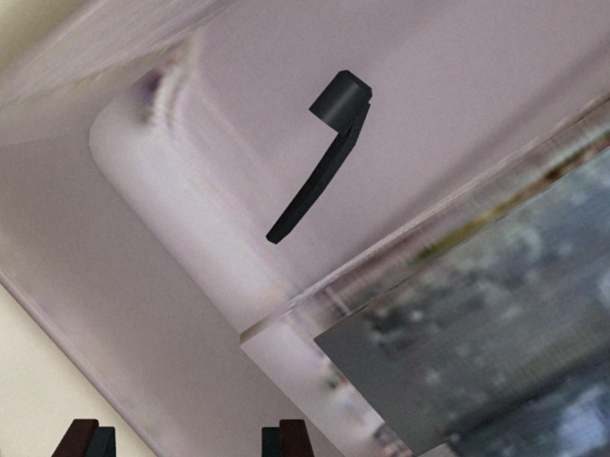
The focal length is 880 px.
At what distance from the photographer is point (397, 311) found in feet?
0.74

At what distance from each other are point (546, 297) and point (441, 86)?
6.1 centimetres

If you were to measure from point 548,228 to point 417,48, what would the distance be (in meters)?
0.06

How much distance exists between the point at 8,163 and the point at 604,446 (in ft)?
0.54

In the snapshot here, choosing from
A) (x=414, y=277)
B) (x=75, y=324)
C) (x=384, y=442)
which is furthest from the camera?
(x=384, y=442)

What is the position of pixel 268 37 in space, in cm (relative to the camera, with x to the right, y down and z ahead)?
(-0.9, -5.0, 22.7)

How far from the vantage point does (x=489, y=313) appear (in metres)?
0.22

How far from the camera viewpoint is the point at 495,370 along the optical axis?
229 mm

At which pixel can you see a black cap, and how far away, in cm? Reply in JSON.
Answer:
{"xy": [354, 105], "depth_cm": 22.2}

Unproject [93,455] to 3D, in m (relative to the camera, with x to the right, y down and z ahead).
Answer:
(-0.033, 0.036, 0.137)

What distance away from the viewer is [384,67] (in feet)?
0.76

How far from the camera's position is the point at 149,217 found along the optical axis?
0.24 meters

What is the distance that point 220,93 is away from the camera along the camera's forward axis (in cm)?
23.0

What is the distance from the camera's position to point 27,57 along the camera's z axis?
0.543 feet

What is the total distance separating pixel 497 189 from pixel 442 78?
0.107 feet

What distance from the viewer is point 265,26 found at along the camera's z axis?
226 millimetres

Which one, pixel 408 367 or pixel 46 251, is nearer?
pixel 46 251
